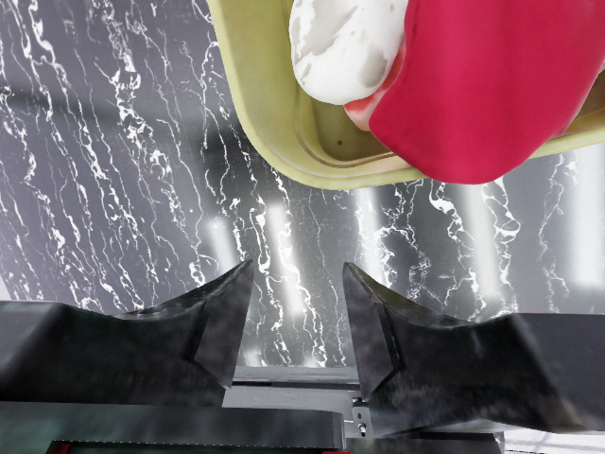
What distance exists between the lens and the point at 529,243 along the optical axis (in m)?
0.288

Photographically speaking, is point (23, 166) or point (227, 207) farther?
point (23, 166)

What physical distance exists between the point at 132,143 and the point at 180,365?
0.443 metres

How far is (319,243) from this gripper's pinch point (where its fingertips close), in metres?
0.213

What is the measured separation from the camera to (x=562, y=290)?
29.0 cm

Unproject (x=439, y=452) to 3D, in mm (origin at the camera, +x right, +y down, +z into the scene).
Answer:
(34, 56, 60)

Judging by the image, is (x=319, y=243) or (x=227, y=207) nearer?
(x=319, y=243)

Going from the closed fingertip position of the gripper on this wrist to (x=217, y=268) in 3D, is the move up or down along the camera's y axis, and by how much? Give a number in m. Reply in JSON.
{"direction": "down", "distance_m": 0.050}

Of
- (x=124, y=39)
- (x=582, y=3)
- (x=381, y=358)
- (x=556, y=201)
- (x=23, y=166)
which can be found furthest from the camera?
(x=23, y=166)

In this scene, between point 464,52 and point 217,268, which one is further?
point 217,268

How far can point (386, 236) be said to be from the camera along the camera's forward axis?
328 mm

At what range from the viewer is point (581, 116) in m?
0.167

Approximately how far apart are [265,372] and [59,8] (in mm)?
678

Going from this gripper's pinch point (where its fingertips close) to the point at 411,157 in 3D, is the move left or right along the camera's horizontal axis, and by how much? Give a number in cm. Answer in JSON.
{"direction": "right", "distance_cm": 6.6}

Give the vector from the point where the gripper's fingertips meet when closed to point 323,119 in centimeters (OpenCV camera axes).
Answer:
(2.9, -15.6, 17.0)

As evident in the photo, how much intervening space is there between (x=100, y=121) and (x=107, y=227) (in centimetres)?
18.3

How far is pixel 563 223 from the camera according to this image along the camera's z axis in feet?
0.904

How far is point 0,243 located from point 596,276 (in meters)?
1.038

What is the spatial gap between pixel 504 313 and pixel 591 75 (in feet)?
0.946

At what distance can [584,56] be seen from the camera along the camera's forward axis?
4.74 inches

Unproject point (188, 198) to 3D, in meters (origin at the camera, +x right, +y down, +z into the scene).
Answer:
(-0.183, -0.046, 0.392)

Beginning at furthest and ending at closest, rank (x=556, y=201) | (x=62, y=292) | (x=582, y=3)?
(x=62, y=292) → (x=556, y=201) → (x=582, y=3)

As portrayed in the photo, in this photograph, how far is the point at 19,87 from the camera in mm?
429

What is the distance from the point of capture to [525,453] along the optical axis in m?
0.342

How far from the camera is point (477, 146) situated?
12.2 centimetres

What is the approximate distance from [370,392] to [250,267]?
81 mm

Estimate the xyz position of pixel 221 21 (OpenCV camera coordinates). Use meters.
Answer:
(-0.052, -0.132, 0.157)
